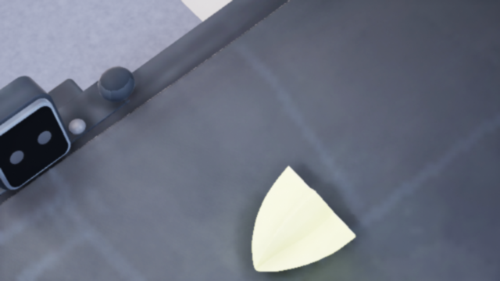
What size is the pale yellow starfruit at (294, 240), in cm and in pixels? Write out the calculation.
Actual size ≈ 4.1 cm
Endpoints: (261, 204), (313, 261)
Size in pixels = √((313 − 261)² + (261 − 204)²) = 77 px
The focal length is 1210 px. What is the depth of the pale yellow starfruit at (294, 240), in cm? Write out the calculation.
Distance = focal length × actual size / size in pixels = 1210 × 4.1 / 77 = 64.4 cm
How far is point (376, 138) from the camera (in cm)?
66.7
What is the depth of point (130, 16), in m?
1.63
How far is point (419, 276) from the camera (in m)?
0.63
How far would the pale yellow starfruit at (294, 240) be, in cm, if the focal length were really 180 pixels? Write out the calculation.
Distance = focal length × actual size / size in pixels = 180 × 4.1 / 77 = 9.6 cm
